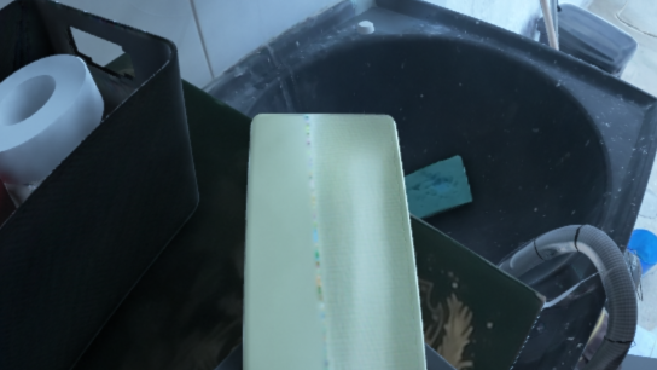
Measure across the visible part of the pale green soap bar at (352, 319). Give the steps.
Actual size ≈ 3.5 cm
Opposite edges: (243, 319), (421, 319)
Apparent size = 421 - 243 = 178 px
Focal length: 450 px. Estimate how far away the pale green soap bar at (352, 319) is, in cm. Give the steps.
Depth = focal length × actual size / apparent size = 450 × 3.5 / 178 = 8.8 cm
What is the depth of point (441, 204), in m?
0.655
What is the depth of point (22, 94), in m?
0.134
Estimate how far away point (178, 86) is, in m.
0.116
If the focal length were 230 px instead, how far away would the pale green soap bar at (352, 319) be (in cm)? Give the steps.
Depth = focal length × actual size / apparent size = 230 × 3.5 / 178 = 4.5 cm
